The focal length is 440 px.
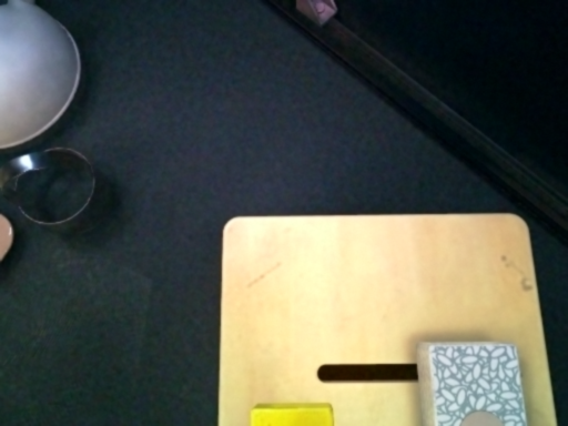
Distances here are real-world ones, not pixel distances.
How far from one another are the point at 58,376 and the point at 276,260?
8.00 inches

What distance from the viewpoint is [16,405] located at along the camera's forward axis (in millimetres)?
305

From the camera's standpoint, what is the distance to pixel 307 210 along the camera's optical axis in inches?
13.21

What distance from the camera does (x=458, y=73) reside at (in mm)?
307

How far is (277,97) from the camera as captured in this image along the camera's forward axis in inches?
14.16

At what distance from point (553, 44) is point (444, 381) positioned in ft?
0.613

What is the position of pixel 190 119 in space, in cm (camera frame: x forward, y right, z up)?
(35.6, -7.6, 7.6)

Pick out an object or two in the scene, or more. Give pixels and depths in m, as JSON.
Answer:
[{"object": "dark open cylinder", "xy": [31, 185], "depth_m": 0.326}]

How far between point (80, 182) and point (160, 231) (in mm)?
76

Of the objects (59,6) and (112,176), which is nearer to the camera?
(112,176)

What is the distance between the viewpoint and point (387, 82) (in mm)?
340

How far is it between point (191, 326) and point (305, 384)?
0.138m

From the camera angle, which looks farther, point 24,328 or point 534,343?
point 24,328

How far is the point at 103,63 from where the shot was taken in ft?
1.216

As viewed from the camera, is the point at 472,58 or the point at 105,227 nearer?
the point at 472,58

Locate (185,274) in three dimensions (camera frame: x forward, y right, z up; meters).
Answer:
(0.325, -0.072, -0.045)

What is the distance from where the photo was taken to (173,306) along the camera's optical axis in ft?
1.049

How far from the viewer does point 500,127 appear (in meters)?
0.323
